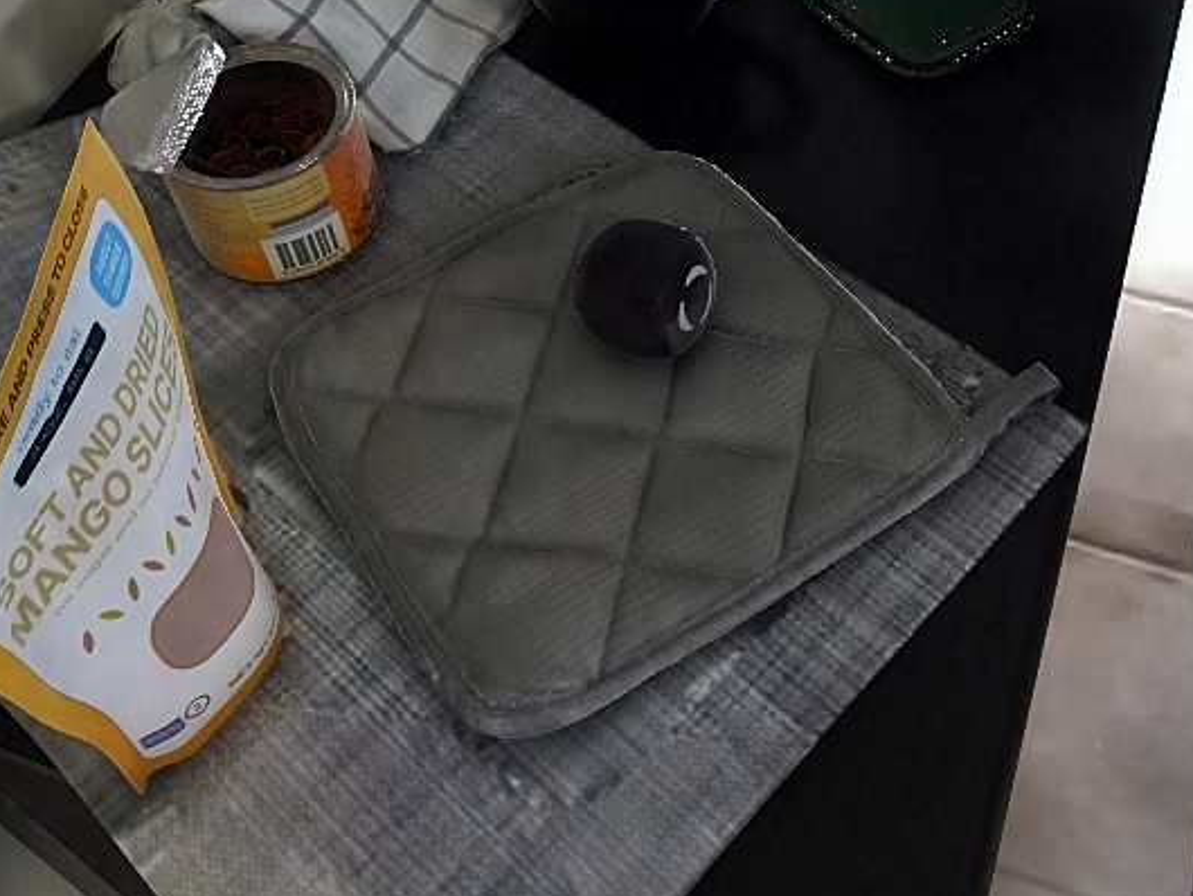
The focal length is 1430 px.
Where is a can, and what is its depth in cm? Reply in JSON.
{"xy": [307, 233], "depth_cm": 58.6}
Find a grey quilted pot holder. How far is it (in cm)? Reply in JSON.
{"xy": [521, 539], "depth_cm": 50.9}
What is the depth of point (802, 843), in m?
0.449
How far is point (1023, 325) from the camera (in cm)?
57.3
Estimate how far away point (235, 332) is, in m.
0.589
